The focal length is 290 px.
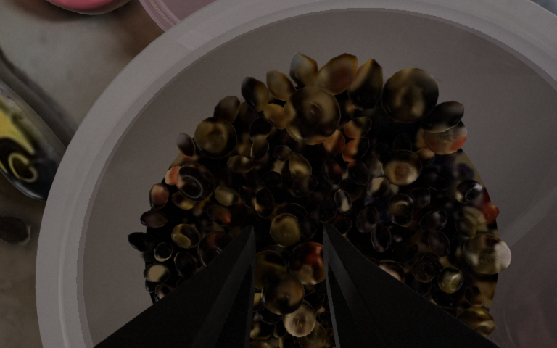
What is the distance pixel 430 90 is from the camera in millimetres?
112

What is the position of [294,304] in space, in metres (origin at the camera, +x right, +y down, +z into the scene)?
(0.007, 0.052, 0.117)

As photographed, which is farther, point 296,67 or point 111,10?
point 111,10

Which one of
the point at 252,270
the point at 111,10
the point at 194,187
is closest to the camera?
the point at 252,270

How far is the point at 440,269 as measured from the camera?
12.6 centimetres

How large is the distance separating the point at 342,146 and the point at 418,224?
56 millimetres

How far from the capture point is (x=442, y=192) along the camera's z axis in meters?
0.135

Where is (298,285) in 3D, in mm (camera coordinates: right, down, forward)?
(8, 45, 116)

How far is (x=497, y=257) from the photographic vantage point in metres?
0.125

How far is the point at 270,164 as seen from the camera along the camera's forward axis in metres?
0.137

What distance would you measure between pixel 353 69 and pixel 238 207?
0.079 m

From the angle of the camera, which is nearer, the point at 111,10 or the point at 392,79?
the point at 392,79

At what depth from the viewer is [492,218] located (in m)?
0.129

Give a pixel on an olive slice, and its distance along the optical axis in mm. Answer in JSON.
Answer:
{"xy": [307, 260], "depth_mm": 120}

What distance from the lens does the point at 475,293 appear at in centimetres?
13.1

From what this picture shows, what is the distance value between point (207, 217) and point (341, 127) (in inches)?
3.01

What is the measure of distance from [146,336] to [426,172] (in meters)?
0.126

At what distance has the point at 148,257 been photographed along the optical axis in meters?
0.137
